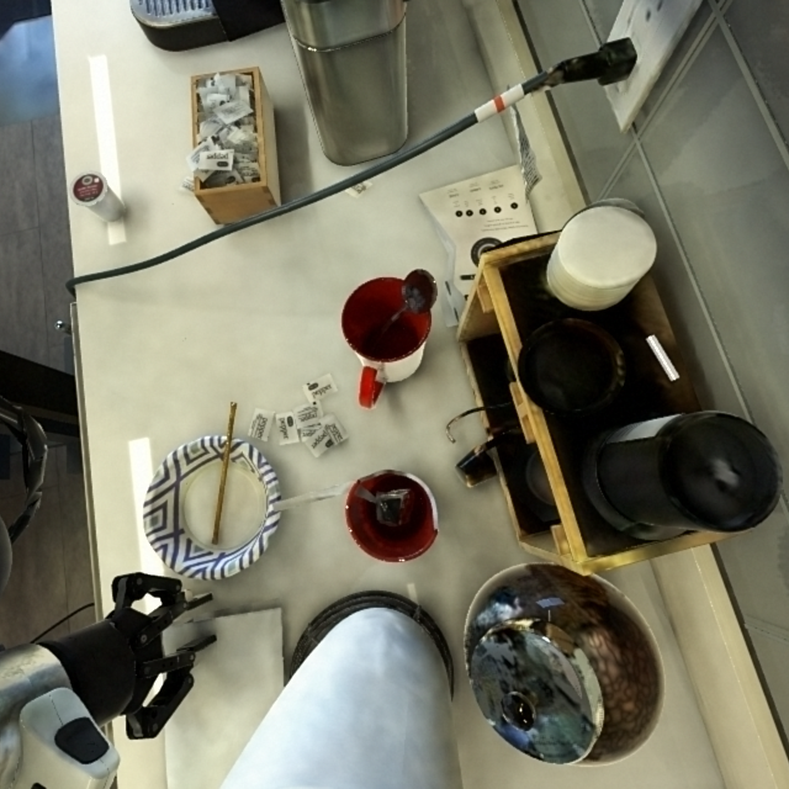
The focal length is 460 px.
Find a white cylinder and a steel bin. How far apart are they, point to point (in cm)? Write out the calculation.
White cylinder: pixel (592, 268), depth ≈ 32.3 cm
Steel bin: pixel (367, 118), depth ≈ 55.1 cm
Offset across the image ≈ 29.7 cm
Depth offset = 55.1 - 32.3 = 22.8 cm
Distance = √(offset across the image² + depth offset²) = √(29.7² + 22.8²) = 37.4 cm
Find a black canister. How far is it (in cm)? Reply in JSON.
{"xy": [651, 474], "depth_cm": 26.0}
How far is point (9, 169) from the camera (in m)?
1.678
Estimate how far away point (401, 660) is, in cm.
34.6
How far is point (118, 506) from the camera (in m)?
0.538
